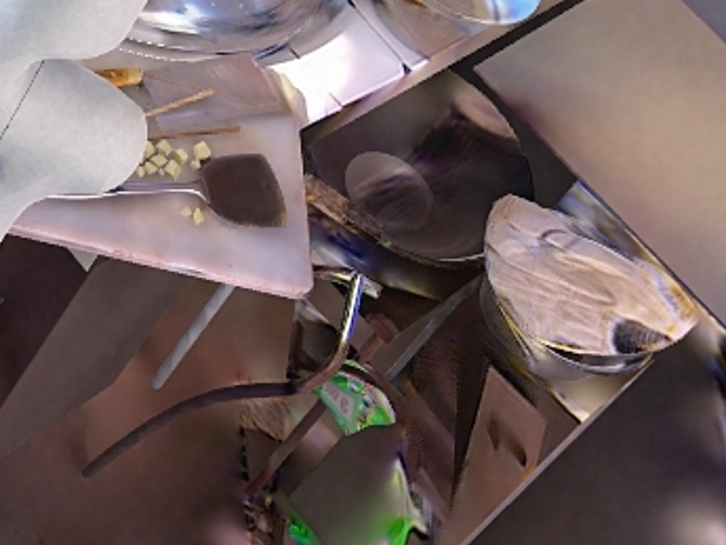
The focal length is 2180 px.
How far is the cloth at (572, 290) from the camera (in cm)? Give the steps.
Physical span: about 27.9 cm
Opposite edges: (484, 245), (672, 342)
Apparent span = sqrt((672 - 484)^2 + (342 - 245)^2) = 212 px
Distance = focal length * physical span / apparent span = 2180 * 27.9 / 212 = 286.9 cm
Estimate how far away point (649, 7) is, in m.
3.273
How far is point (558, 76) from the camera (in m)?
3.061
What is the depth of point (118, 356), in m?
3.075
